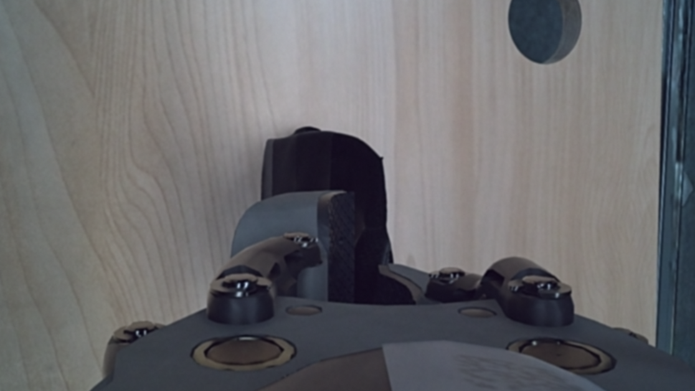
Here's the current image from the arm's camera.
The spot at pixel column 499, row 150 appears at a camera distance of 378 mm.
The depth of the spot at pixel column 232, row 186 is 327 mm.
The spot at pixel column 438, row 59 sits 359 mm from the camera.
